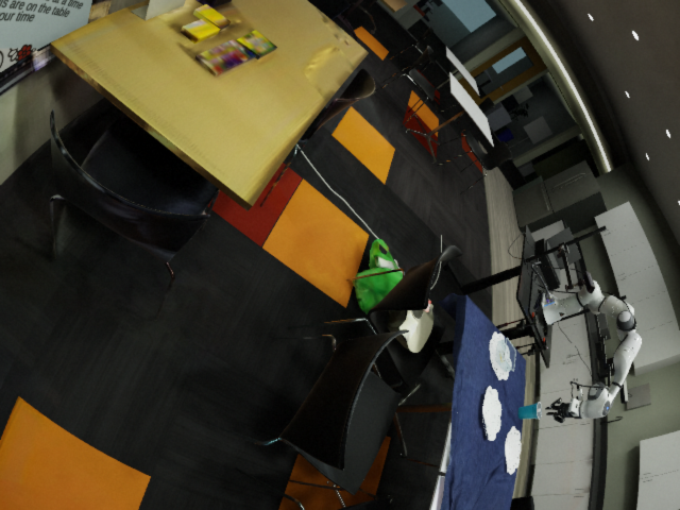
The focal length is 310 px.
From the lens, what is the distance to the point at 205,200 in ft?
3.145

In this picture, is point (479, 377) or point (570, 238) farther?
point (570, 238)

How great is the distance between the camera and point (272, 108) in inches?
36.78

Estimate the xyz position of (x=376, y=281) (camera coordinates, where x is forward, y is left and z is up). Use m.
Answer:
(1.830, -0.215, -0.153)

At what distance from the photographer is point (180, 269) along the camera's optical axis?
127.9cm

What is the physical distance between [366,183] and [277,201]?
0.883m

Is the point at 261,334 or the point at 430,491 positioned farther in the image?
the point at 430,491

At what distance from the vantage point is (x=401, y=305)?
1.119m

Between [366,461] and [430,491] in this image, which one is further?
[430,491]

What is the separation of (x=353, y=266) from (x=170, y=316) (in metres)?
1.156

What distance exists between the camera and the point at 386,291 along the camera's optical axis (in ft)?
5.928

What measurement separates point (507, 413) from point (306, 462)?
1017 millimetres

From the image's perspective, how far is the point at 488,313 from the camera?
3.081 meters

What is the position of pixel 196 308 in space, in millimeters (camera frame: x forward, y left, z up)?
(1269, 632, -236)

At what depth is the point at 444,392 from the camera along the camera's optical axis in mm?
2164

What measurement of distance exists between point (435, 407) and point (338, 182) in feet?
5.212

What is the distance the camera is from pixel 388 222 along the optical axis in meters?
2.415
